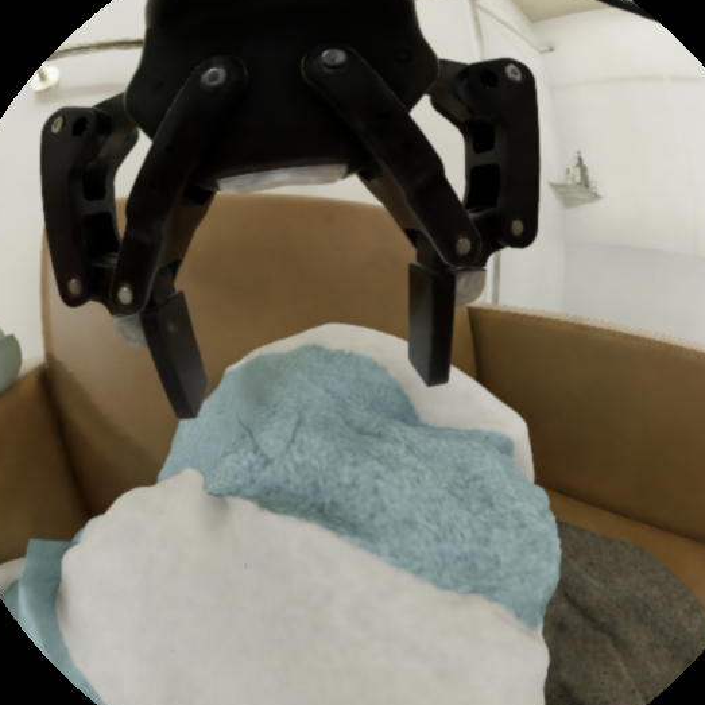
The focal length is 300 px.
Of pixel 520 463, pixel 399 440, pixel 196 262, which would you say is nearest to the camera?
pixel 399 440

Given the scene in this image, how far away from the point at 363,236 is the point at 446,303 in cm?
30.6

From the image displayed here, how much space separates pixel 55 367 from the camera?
0.179 m

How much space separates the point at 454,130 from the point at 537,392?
0.691m

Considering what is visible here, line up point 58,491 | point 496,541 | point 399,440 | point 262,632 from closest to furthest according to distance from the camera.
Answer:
1. point 262,632
2. point 496,541
3. point 399,440
4. point 58,491

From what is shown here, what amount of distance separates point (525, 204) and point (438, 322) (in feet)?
0.142

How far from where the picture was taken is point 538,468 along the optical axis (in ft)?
1.276

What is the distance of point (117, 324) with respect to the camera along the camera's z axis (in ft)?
0.234

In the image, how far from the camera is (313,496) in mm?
73

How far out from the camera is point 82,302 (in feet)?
0.203

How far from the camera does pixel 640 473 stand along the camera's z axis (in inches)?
9.73

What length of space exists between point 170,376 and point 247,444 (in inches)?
1.28

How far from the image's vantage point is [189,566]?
0.204 ft

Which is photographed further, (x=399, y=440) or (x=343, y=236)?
(x=343, y=236)

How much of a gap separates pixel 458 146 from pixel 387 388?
0.802 metres

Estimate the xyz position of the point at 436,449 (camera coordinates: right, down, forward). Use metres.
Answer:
(0.026, 0.030, 0.089)

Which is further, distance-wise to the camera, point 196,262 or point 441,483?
point 196,262

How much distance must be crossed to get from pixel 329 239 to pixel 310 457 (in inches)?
11.70

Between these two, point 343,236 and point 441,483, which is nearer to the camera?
point 441,483

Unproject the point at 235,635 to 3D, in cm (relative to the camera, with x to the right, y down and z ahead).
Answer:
(-2.6, 5.9, 4.1)

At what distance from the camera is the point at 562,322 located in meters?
0.338

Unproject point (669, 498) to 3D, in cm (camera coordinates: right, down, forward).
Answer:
(40.9, 19.0, 20.5)

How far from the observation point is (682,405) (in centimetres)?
20.0
